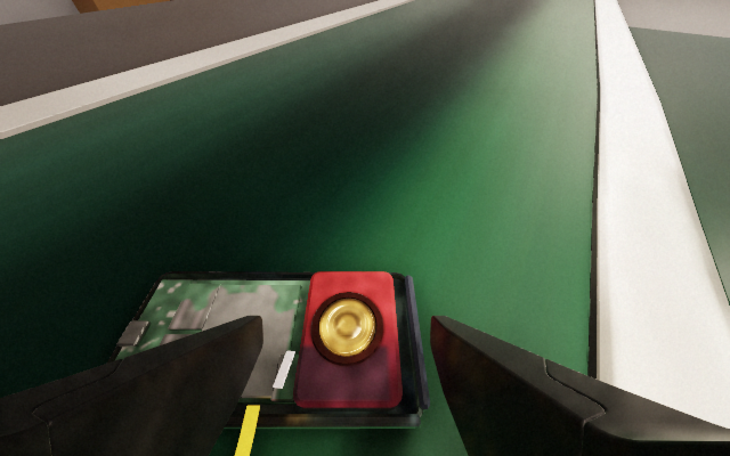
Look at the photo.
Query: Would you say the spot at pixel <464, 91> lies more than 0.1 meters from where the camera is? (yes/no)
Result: yes
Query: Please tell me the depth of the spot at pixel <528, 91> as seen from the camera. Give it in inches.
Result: 11.1
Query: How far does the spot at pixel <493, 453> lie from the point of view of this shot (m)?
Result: 0.047
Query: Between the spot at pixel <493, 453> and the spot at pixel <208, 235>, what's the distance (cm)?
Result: 15.0
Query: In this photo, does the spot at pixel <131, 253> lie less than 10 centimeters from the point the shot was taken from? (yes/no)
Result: no
